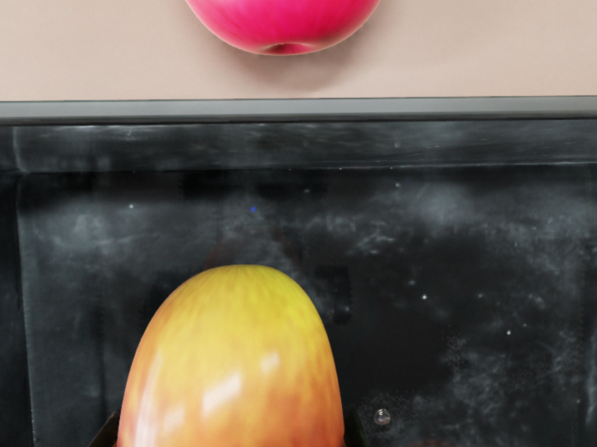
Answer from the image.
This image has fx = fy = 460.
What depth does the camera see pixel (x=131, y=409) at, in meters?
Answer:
The camera is 0.112 meters from pixel (x=131, y=409).
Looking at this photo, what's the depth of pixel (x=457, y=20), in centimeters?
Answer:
Approximately 19.3 centimeters.
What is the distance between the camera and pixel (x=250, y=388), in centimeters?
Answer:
Depth: 10.6 centimeters.
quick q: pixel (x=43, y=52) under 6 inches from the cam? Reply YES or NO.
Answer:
NO.
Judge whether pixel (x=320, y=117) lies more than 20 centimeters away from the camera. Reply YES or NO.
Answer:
NO.
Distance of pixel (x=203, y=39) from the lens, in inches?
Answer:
7.4 inches or so.
